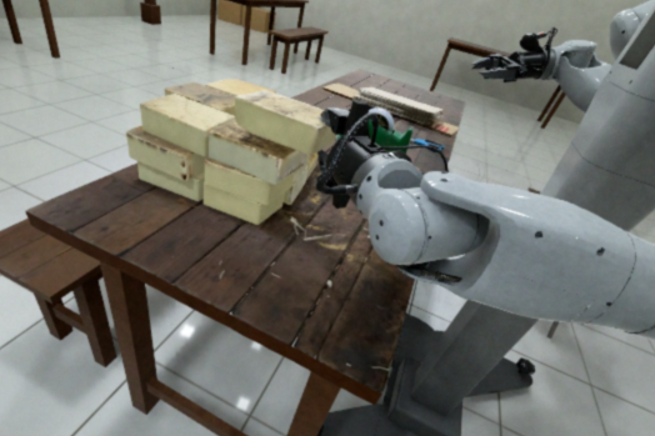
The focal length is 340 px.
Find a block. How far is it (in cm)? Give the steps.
Location: (228, 183)
Endpoints: (205, 175), (287, 190)
Apparent size = √((287 - 205)² + (190 - 175)²) = 83 px
True size ≈ 14.8 cm
Depth = focal length × true size / apparent size = 340 × 14.8 / 83 = 60.6 cm
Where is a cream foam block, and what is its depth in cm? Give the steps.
Location: (284, 126)
Endpoints: (235, 102), (334, 139)
Apparent size = √((334 - 235)² + (139 - 102)²) = 106 px
True size ≈ 16.5 cm
Depth = focal length × true size / apparent size = 340 × 16.5 / 106 = 52.9 cm
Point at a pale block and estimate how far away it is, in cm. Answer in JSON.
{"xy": [176, 116], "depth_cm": 58.4}
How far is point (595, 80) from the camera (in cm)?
87.3
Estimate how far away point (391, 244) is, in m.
0.317
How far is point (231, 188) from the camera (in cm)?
60.0
